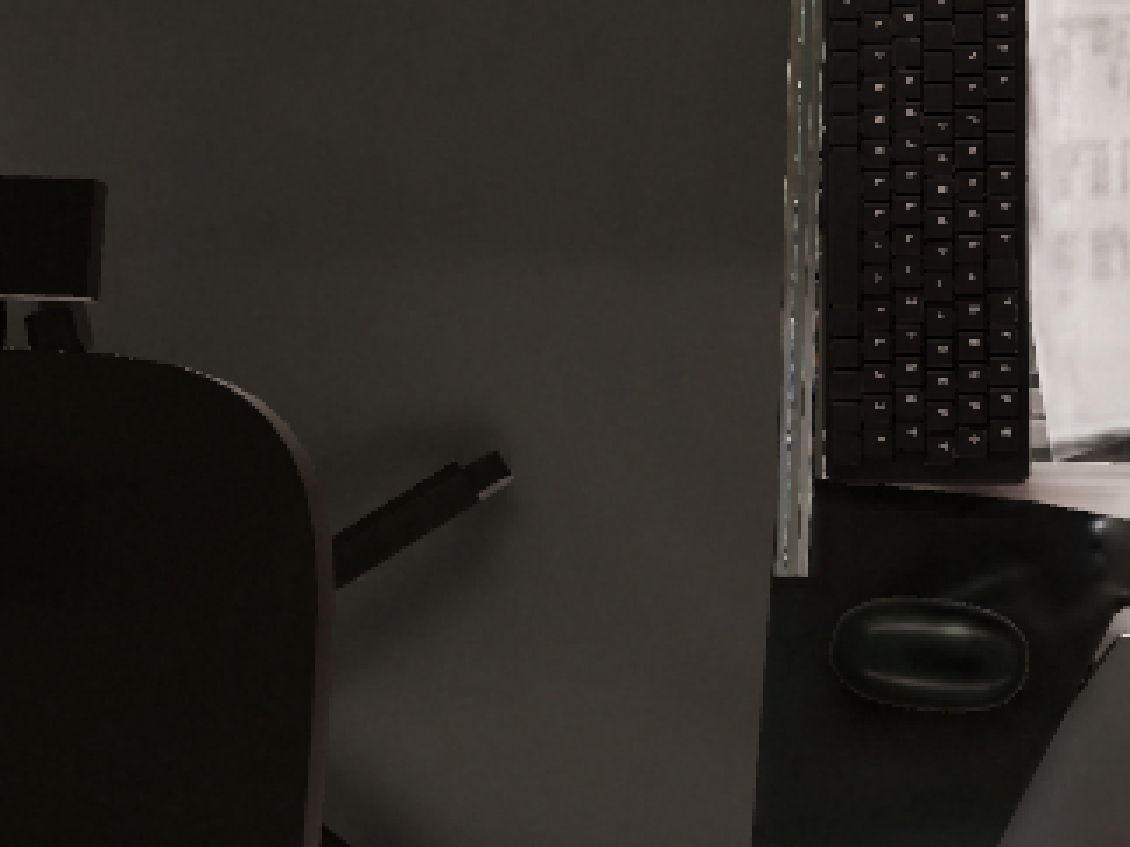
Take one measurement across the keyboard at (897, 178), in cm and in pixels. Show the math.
True span: about 11.5 cm
Opposite edges: (822, 178), (1028, 178)
Apparent span = 1028 - 822 = 206 px
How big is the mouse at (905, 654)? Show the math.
True span: about 10.8 cm
Opposite edges: (829, 654), (1028, 654)
Apparent span = 1028 - 829 = 199 px
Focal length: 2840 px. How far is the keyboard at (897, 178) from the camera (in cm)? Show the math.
Distance = focal length * true span / apparent span = 2840 * 11.5 / 206 = 158.5 cm
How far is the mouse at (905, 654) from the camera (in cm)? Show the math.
Distance = focal length * true span / apparent span = 2840 * 10.8 / 199 = 154.1 cm
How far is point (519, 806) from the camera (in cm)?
229.5
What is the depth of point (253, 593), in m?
1.845
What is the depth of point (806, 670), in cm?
156.4
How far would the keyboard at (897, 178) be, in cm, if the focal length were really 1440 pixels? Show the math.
Distance = focal length * true span / apparent span = 1440 * 11.5 / 206 = 80.4 cm
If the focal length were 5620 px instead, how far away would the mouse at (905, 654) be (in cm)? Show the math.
Distance = focal length * true span / apparent span = 5620 * 10.8 / 199 = 305.0 cm
